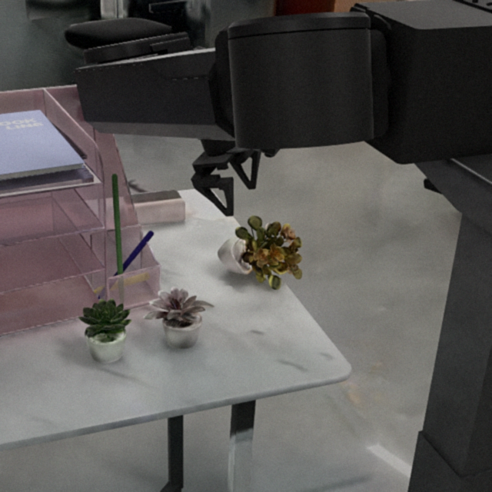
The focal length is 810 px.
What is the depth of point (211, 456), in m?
2.09
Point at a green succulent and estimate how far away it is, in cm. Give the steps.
Position in the image: (102, 323)
Edge pixels: (100, 299), (119, 358)
Size in pixels = sqrt((119 - 100)**2 + (358 - 299)**2) = 62 px
Actual size ~ 9.3 cm
Depth = focal length * actual size / size in pixels = 810 * 9.3 / 62 = 121.5 cm
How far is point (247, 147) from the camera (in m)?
0.67
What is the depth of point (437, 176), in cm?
73.5
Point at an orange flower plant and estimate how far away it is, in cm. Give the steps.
Position in the image: (241, 255)
Edge pixels: (233, 236), (297, 263)
Size in pixels = sqrt((297 - 233)**2 + (263 - 236)**2) = 69 px
Actual size ~ 12.3 cm
Depth = focal length * actual size / size in pixels = 810 * 12.3 / 69 = 144.4 cm
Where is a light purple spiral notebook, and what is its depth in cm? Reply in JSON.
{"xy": [31, 148], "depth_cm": 122.4}
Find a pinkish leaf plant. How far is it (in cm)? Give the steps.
Position in the image: (179, 325)
Edge pixels: (151, 300), (200, 330)
Size in pixels = sqrt((200 - 151)**2 + (330 - 300)**2) = 57 px
Actual size ~ 8.8 cm
Depth = focal length * actual size / size in pixels = 810 * 8.8 / 57 = 125.1 cm
